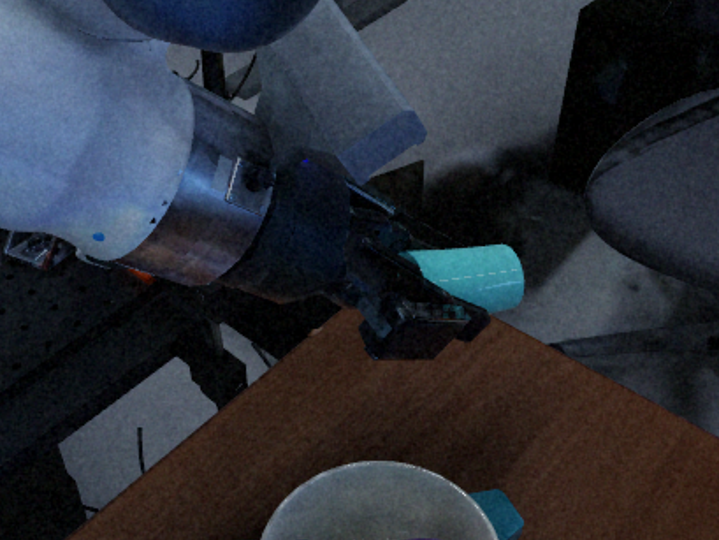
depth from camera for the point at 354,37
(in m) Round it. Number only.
0.4
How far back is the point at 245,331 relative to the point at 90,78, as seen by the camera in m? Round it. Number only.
1.3
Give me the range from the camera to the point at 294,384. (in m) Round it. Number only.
0.7
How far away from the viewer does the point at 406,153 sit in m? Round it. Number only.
2.2
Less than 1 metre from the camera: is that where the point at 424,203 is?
no
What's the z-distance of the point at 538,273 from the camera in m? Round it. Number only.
1.9
